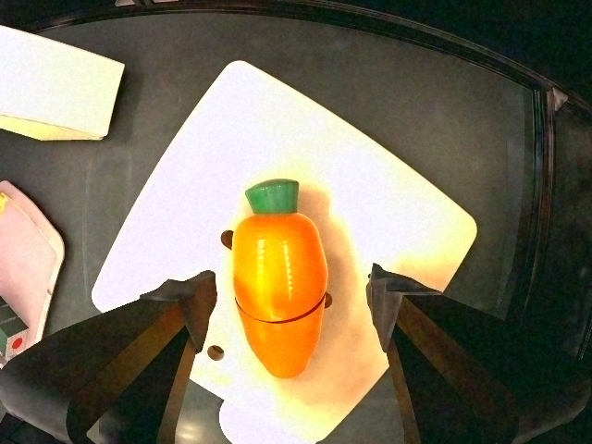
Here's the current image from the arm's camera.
Operator: Would a 5 centimetres advance of the TCP along its approach vector fall short of the knife block at (43, 82)?
a: Yes
b: No
Robot: a
Operator: Would the gripper still be short of the spot at (191, 258) after advancing 4 centimetres in the direction it points?
a: Yes
b: No
Robot: b
Operator: Determine whether the gripper is lined up with the spot at (315, 187) to a tolerance of 1 centimetre.
a: No
b: Yes
Robot: a
